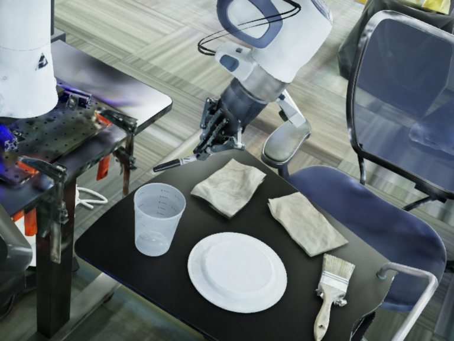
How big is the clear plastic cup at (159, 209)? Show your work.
Physical span ≈ 13.4 cm
Opposite edges: (159, 183), (159, 255)
Span in the image = 255 - 183 = 72 px
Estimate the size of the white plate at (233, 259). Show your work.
Physical span ≈ 18.9 cm
Opposite edges: (188, 272), (285, 272)
Span in the image = 285 - 188 = 97 px
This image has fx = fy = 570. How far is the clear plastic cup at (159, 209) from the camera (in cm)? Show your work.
Depth = focal length · physical span / span in the image = 570 · 13.4 / 72 = 106.1 cm
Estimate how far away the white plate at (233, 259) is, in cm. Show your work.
Depth = focal length · physical span / span in the image = 570 · 18.9 / 97 = 111.1 cm
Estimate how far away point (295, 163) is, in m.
2.54
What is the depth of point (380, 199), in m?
1.66
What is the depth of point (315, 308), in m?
1.05
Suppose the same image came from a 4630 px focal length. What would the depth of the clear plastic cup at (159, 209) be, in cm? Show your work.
Depth = focal length · physical span / span in the image = 4630 · 13.4 / 72 = 861.7 cm
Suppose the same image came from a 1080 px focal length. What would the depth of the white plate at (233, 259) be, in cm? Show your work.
Depth = focal length · physical span / span in the image = 1080 · 18.9 / 97 = 210.4 cm
